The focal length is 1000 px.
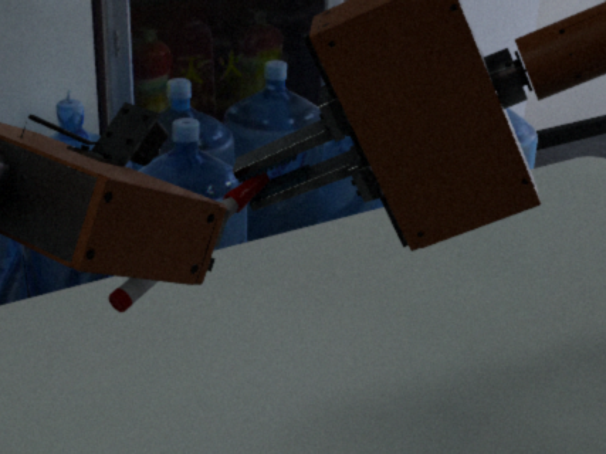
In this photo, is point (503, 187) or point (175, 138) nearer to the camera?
point (503, 187)

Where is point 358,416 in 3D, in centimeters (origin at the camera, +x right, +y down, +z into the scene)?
(4.6, 15.7, 83.2)

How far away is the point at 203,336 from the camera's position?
93.4cm

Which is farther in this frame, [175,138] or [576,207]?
[175,138]

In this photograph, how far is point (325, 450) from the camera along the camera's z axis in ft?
2.594

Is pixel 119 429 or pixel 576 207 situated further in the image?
pixel 576 207

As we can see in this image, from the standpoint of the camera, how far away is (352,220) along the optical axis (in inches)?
46.04

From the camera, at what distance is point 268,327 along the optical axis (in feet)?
3.128

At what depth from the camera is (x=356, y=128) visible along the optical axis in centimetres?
61.4

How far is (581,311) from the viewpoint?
39.25 inches

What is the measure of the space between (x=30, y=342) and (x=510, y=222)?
56.8 centimetres

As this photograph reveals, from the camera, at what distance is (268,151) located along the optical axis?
25.38 inches

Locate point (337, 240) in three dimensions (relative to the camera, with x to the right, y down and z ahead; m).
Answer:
(0.038, 0.015, 1.122)

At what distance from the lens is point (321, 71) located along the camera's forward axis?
607 millimetres

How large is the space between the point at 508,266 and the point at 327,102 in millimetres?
525

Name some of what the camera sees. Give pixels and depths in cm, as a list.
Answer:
- white marker (131, 291): 58.2 cm
- red marker cap (241, 197): 63.5 cm

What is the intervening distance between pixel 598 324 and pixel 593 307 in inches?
1.29

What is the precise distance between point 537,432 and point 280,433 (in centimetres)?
20.9
